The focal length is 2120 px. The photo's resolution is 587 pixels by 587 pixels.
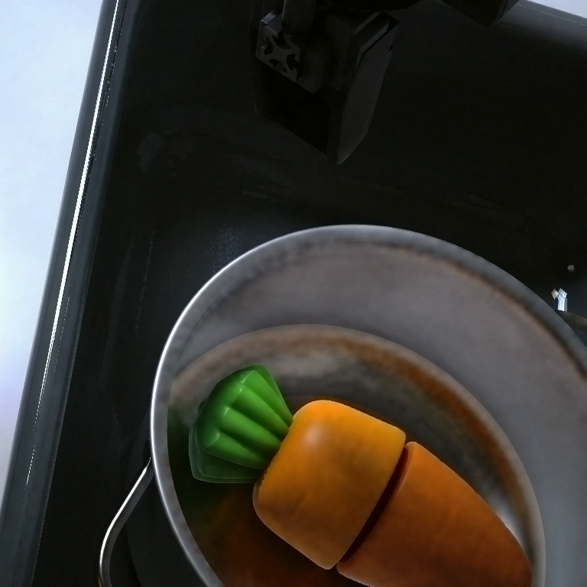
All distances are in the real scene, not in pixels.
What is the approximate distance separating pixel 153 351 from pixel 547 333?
10.1 cm

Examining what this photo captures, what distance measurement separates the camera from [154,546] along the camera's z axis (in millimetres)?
488

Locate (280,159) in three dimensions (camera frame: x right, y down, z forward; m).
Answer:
(-0.004, -0.037, 0.581)

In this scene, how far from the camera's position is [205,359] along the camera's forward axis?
1.773ft

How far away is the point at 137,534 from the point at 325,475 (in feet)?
0.152

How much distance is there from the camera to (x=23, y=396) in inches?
18.01

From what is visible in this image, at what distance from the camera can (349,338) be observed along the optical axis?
21.96 inches

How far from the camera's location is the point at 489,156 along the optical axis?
58.4cm

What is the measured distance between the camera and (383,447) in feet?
1.659

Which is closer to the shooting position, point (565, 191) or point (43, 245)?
point (43, 245)

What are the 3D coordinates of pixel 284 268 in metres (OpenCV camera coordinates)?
(-0.002, -0.006, 0.517)

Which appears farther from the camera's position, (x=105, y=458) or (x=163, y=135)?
(x=163, y=135)

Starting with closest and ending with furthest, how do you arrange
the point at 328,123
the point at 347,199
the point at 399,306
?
the point at 328,123, the point at 399,306, the point at 347,199

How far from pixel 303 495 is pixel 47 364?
0.077 m

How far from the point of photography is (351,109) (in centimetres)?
44.3

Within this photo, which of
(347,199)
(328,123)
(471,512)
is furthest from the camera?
(347,199)

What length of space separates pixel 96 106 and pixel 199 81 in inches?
3.00

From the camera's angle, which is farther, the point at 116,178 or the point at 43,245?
the point at 116,178

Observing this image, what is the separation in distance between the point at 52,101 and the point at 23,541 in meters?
0.114

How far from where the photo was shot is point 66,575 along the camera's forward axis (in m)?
0.507

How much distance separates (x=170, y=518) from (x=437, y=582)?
0.250 feet

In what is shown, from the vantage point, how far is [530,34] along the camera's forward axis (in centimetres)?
55.3

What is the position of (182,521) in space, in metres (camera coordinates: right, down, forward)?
(-0.024, 0.050, 0.466)
